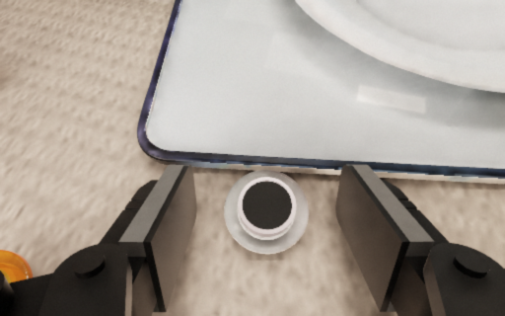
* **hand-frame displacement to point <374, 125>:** 4.4 cm right; 1.4 cm up; 2.9 cm forward
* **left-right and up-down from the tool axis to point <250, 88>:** 0.6 cm left; 2.6 cm up
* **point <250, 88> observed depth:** 11.9 cm
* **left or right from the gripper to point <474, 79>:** Right
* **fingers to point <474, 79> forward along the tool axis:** 2.6 cm
